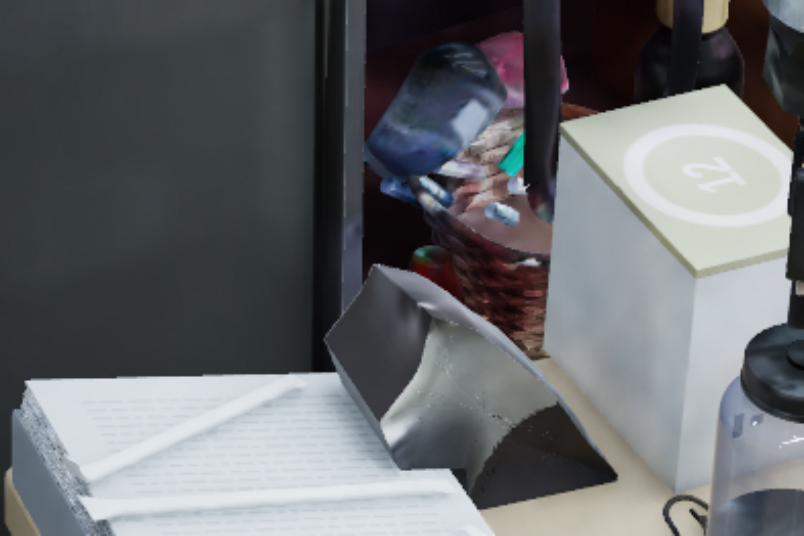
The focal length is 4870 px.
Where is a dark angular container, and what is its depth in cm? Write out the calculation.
Position in the image: (477, 379)
Edges: (352, 302), (547, 496)
Size in the image = sqrt((547 - 352)^2 + (496 - 302)^2) = 275 px
True size: about 15.6 cm
Distance from the camera = focal length * true size / size in the image = 4870 * 15.6 / 275 = 276.3 cm
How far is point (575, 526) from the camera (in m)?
2.71
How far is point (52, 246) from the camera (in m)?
3.00
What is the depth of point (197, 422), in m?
2.66
